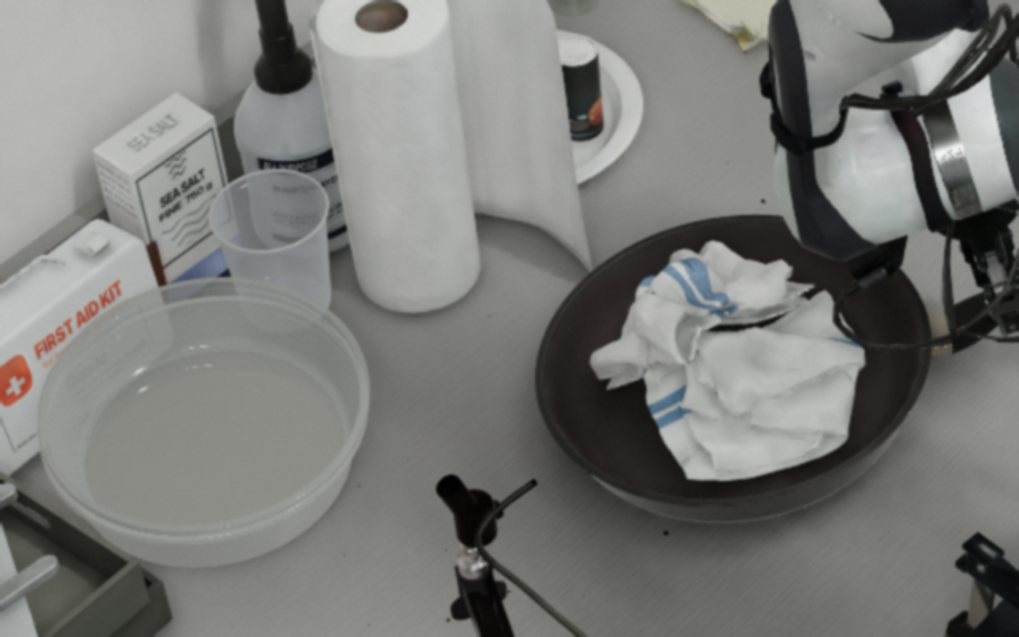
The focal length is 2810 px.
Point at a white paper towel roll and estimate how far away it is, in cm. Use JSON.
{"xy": [413, 136], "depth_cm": 222.3}
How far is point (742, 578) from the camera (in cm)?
213.4
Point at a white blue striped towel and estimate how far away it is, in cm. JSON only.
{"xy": [739, 400], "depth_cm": 216.4}
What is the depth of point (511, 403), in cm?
228.1
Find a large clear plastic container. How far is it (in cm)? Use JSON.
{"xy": [252, 448], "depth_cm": 224.6}
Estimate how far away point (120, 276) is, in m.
2.274
